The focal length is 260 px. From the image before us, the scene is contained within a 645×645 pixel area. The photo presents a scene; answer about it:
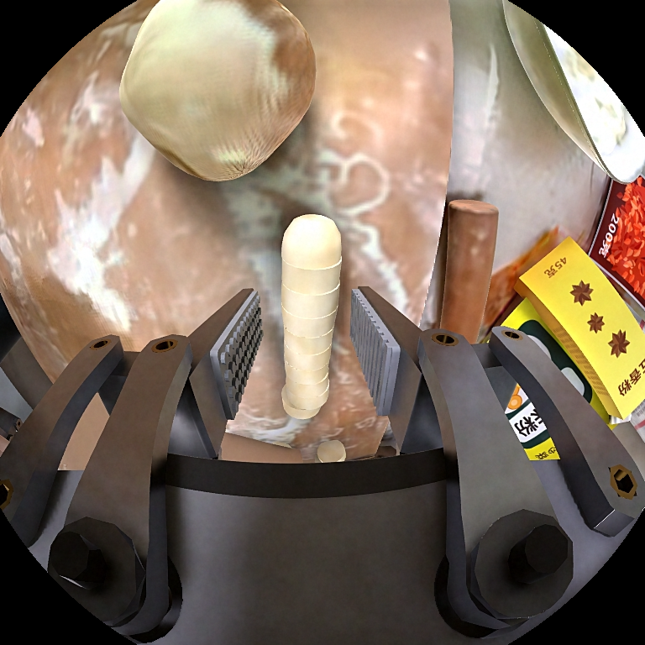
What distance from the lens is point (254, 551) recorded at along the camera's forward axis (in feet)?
0.055

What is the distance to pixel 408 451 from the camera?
5.4 centimetres

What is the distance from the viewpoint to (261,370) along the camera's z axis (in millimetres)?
155

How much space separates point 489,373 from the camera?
0.046m

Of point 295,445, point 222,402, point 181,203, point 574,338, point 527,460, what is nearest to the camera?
point 527,460

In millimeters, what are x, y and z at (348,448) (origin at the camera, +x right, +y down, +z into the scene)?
(26, 126, 233)

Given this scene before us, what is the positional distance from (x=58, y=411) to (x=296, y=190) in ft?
0.346

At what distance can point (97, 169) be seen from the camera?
0.071m

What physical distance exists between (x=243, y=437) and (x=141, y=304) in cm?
13.8

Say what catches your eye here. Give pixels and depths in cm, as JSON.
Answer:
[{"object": "dough", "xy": [311, 306], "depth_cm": 10.3}, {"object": "yellow spice box", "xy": [602, 354], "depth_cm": 10.2}, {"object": "brown rolling pin", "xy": [463, 287], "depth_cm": 13.1}]

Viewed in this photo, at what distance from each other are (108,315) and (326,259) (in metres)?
0.134

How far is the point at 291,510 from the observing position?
0.022m

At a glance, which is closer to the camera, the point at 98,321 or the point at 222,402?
the point at 222,402

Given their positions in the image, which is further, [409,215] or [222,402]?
[409,215]

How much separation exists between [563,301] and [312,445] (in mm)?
241

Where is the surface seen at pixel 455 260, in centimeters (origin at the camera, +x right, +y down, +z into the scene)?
(7.4, -3.4, 12.6)

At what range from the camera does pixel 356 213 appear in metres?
0.106

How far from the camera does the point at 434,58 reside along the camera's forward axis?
0.200 ft
